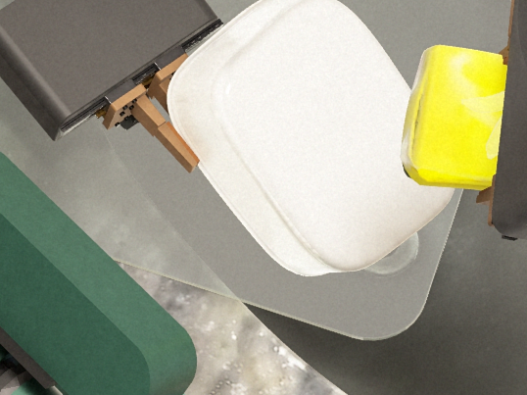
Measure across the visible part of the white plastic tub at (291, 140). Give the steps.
Actual size: about 18.9 cm
Edges: (227, 23), (395, 247)
Apparent size = sqrt((395 - 227)^2 + (247 - 23)^2) = 280 px
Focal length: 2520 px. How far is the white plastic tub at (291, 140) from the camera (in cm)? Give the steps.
Distance from the camera = focal length * actual size / apparent size = 2520 * 18.9 / 280 = 170.1 cm
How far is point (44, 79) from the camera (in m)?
1.68
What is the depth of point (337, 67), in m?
1.65
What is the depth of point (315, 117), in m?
1.65
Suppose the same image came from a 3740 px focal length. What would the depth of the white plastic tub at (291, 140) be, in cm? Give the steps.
Distance from the camera = focal length * actual size / apparent size = 3740 * 18.9 / 280 = 252.4 cm
